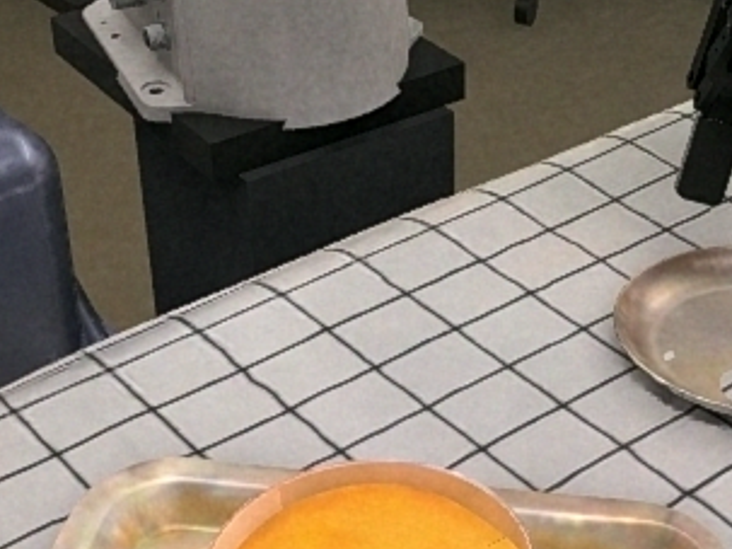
Work out how far the silver round dish near (711, 305) is from pixel (433, 451). Use millimeters. Number only. Answer: 172
Can you tell how far pixel (119, 59) is from the camera? Use millimeters. Number only. Answer: 1002
Camera-to-silver round dish near (711, 305) range? Use millimeters. Number only. Answer: 810
